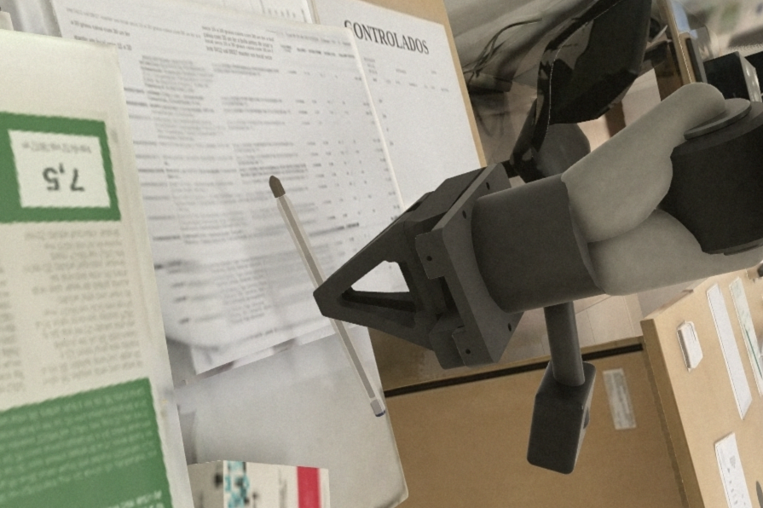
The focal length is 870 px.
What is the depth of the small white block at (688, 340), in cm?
164.1
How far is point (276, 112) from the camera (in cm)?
57.5
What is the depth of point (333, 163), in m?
0.616
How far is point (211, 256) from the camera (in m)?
0.486
